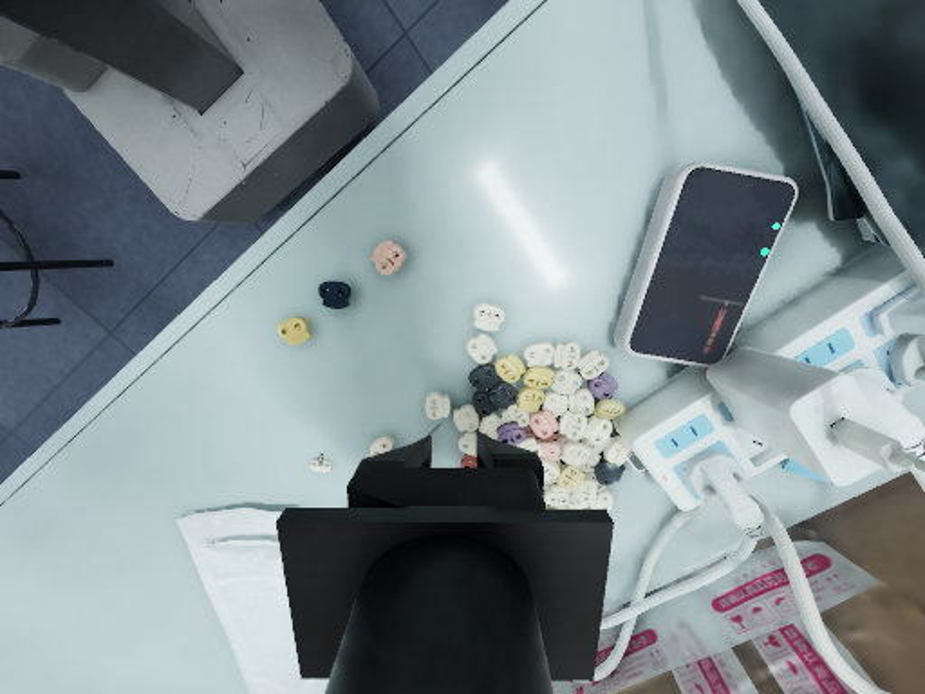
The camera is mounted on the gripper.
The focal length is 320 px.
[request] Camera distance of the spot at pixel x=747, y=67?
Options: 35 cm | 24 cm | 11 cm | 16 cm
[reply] 16 cm
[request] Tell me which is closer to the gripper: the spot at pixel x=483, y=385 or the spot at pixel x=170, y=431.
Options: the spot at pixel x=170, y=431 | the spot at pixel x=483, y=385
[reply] the spot at pixel x=483, y=385
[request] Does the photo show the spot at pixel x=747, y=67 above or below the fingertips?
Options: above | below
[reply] above
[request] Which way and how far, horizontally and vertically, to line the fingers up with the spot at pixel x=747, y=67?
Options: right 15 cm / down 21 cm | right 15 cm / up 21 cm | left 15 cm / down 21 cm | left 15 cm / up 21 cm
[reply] right 15 cm / up 21 cm
